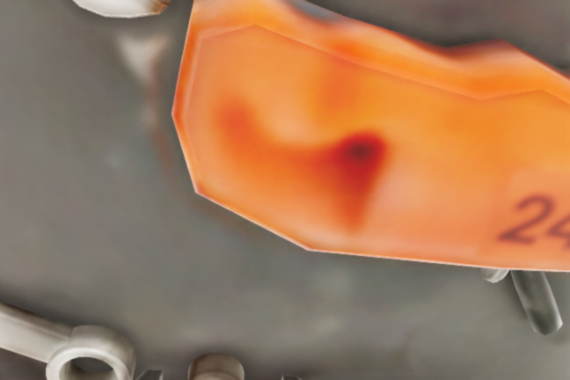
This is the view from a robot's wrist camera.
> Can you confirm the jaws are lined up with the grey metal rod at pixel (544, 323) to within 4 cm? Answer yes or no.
No.
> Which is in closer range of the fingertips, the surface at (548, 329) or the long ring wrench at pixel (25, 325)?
The long ring wrench at pixel (25, 325).
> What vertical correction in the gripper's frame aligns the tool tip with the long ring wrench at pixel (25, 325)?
Up by 1.1 cm.
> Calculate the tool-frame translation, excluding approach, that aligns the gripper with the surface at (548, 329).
Right by 6.1 cm, up by 1.1 cm.
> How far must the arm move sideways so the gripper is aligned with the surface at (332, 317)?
Right by 2.2 cm.
